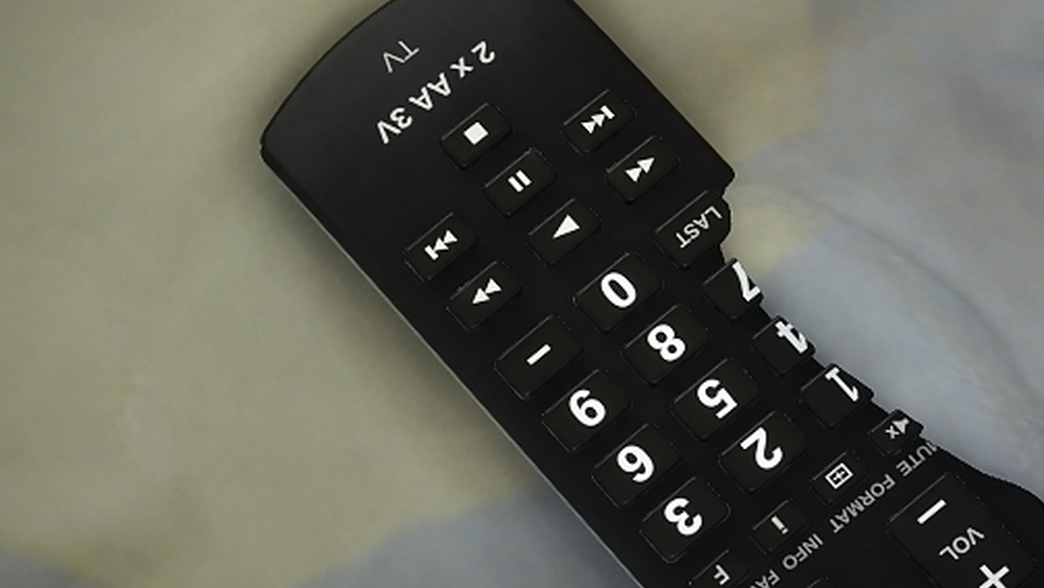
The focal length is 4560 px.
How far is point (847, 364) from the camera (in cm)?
63.2
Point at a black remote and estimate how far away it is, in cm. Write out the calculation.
Pixel: (899, 551)
Edge pixels: (599, 543), (812, 345)
Apparent span = √((812 - 599)² + (543 - 345)²) = 291 px
Real span ≈ 4.0 cm
Distance = focal length × real span / apparent span = 4560 × 4.0 / 291 = 62.7 cm
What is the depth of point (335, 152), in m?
0.655
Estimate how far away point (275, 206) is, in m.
0.668
